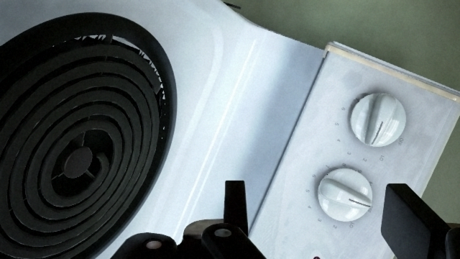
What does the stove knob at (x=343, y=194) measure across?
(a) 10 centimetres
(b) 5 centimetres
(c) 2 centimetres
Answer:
(b) 5 centimetres
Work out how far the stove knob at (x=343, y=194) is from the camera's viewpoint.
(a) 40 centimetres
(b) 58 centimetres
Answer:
(a) 40 centimetres
